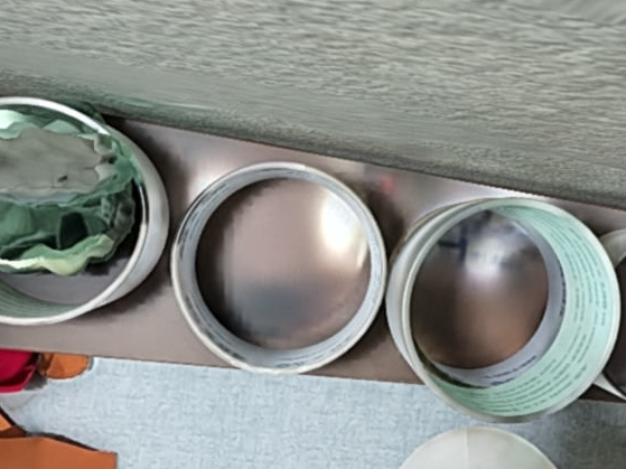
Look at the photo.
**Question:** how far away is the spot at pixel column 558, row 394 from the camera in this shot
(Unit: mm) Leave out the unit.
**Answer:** 256

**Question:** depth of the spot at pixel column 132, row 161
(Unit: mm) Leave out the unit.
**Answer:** 291

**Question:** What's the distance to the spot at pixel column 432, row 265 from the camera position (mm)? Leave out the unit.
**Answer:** 341

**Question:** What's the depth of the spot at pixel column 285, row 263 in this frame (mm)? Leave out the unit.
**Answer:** 340

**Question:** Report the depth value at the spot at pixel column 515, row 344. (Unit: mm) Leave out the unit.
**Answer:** 342

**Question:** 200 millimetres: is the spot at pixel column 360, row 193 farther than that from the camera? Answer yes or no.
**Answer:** Yes.

